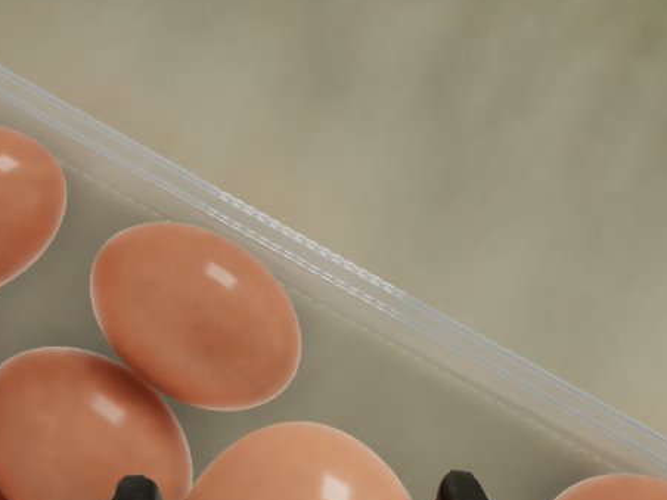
1. Report the depth value at the surface at <291, 31>.
A) 0.434 m
B) 0.232 m
C) 0.124 m
D) 0.066 m
B)
2. How much farther into the scene does the surface at <152, 12> lie than the surface at <284, 468>?
A) 0.120 m
B) 0.078 m
A)
3. Let me know the depth of the surface at <579, 193>.
A) 0.452 m
B) 0.241 m
C) 0.846 m
B)
4. Find the depth of the surface at <579, 15>.
A) 1.045 m
B) 0.242 m
C) 2.170 m
D) 0.503 m
B)
